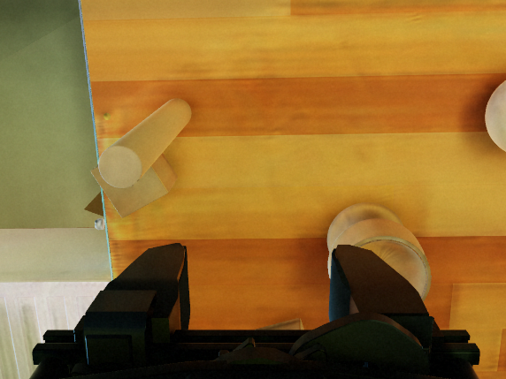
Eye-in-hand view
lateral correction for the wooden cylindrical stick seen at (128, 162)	left by 4.5 cm
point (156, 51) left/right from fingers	left by 5.4 cm
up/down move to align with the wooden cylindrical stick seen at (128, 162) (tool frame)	up by 3.0 cm
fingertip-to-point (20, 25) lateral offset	left by 16.1 cm
